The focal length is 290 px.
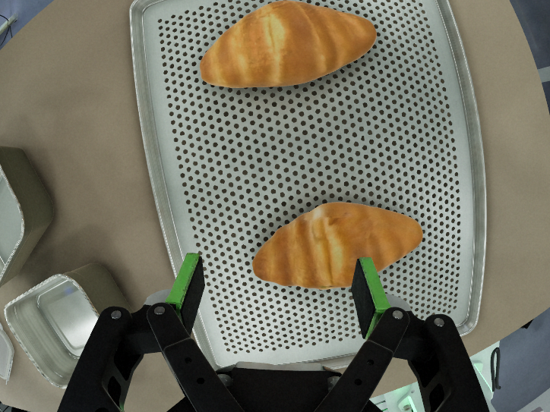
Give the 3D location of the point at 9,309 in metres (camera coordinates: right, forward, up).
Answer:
(-0.331, 0.232, -0.132)

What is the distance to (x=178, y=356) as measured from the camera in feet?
0.267

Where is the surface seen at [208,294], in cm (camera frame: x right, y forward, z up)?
(-6.4, 26.5, -8.6)

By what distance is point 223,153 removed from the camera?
0.787 ft

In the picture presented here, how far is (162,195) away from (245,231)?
0.082 meters

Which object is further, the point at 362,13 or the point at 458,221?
the point at 458,221

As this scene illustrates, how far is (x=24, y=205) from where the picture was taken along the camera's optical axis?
0.208 m

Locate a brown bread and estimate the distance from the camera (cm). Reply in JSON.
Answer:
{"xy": [329, 227], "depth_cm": 20.7}

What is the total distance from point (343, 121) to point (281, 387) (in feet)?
0.689

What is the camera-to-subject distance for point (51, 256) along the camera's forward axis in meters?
0.271

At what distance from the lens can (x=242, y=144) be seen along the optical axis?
0.781ft

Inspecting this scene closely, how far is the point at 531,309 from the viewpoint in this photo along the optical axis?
0.261 m

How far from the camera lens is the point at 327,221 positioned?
0.209 metres

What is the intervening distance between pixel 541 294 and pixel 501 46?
31.6 cm

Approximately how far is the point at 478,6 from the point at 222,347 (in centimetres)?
46.6

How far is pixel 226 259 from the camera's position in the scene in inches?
10.14

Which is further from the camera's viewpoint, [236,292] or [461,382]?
[236,292]

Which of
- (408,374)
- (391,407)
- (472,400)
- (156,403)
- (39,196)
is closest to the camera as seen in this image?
(472,400)
